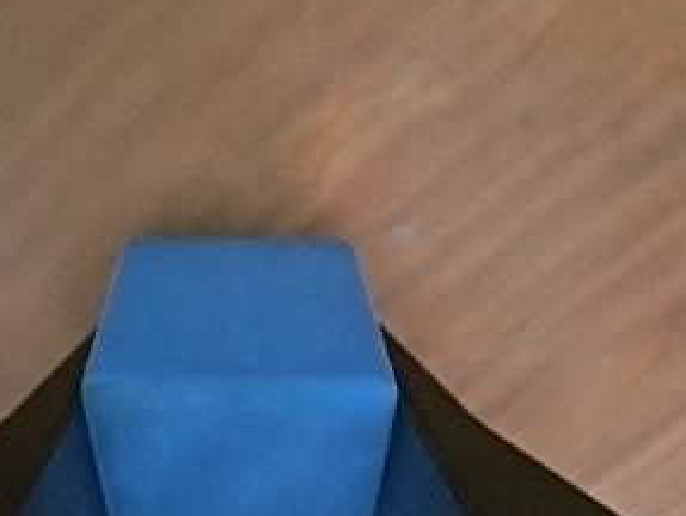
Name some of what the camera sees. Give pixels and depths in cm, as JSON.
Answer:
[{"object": "blue block", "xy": [194, 390], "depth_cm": 5.9}]

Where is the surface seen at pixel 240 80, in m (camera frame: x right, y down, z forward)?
(-0.012, -0.021, 0.076)

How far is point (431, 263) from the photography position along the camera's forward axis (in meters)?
0.092

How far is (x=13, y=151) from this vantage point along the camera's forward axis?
7.6 cm

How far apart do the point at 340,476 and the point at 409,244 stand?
3.5 cm

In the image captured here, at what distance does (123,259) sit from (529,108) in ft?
0.180

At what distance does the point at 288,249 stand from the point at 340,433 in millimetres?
27

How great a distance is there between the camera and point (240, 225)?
86mm

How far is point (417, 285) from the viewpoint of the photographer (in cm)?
9.4

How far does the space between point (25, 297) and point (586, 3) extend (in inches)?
3.37

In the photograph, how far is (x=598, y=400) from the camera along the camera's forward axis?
111mm

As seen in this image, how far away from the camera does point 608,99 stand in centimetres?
8.4

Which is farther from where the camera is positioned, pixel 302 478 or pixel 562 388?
pixel 562 388

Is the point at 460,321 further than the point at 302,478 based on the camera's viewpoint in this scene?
Yes

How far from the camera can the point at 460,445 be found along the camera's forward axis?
5.5 centimetres

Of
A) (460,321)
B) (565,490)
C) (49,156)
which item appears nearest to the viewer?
(565,490)

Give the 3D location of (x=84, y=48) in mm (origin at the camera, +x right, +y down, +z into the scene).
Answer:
(-30, -25, 71)

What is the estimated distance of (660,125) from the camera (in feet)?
0.283
